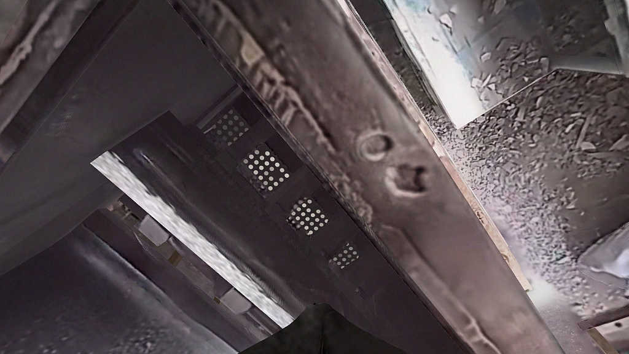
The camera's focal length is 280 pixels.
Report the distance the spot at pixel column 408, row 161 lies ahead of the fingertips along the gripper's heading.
36 mm
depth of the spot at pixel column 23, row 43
126 mm
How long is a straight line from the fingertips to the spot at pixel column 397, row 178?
73 mm
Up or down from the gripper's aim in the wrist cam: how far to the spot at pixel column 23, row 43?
up 109 mm
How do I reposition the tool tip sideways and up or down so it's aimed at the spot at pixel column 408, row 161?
right 43 mm, up 57 mm
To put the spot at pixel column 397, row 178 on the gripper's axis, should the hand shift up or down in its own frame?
up
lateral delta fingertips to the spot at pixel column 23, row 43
left 133 mm
